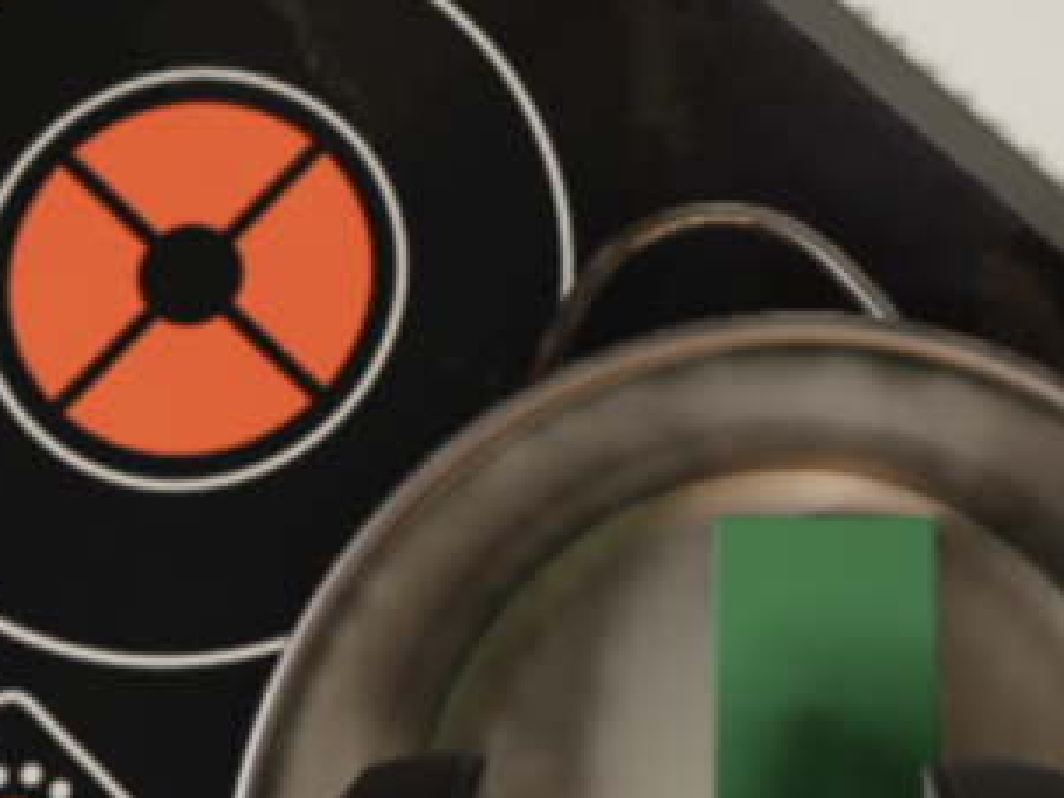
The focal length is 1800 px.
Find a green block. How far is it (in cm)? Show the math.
Pixel: (789, 635)
Endpoints: (714, 691), (940, 691)
Apparent size = 940 - 714 = 226 px
Actual size ≈ 2.5 cm
Depth = focal length · actual size / apparent size = 1800 · 2.5 / 226 = 19.9 cm
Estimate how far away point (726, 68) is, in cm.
26.1
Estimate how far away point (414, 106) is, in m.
0.260
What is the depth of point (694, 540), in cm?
24.5
